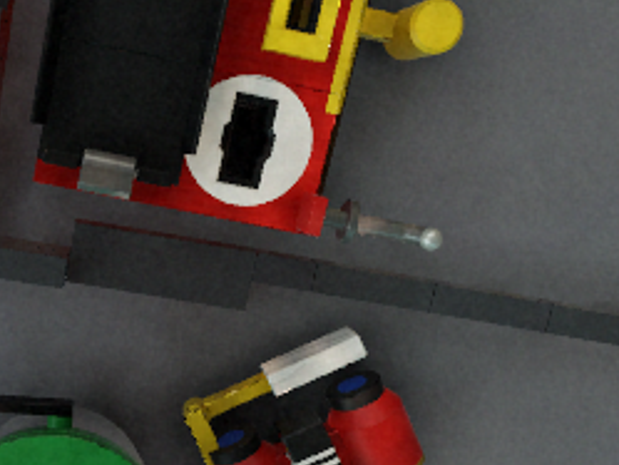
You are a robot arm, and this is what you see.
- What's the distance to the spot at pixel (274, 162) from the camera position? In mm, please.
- Roughly 174 millimetres from the viewpoint.
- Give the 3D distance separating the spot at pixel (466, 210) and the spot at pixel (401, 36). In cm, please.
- I'd say 5.6 centimetres.
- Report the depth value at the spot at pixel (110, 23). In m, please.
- Roughly 0.162 metres from the viewpoint.
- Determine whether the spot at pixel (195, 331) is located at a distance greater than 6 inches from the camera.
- yes
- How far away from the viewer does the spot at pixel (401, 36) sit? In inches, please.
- Its depth is about 7.8 inches.
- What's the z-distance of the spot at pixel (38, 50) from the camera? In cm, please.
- I'd estimate 19.9 centimetres.
